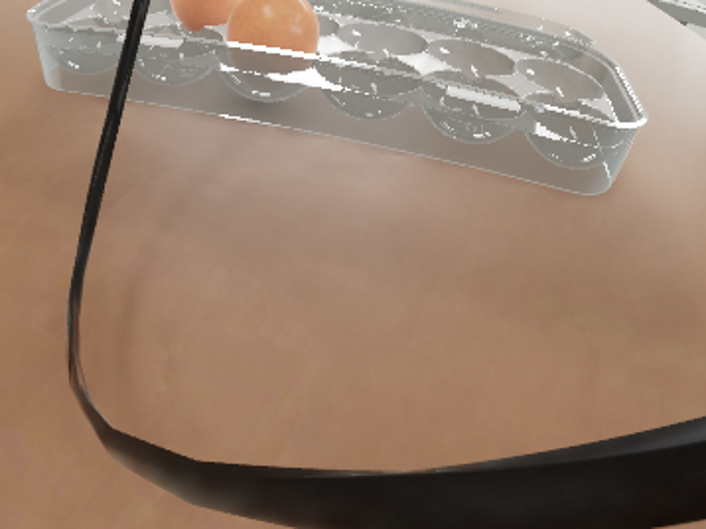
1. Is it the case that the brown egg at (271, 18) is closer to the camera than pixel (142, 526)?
no
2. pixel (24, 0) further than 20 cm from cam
yes
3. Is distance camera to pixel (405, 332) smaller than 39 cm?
yes
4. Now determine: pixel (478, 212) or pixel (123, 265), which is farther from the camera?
pixel (478, 212)
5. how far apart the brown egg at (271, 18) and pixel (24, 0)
around 26.7 cm
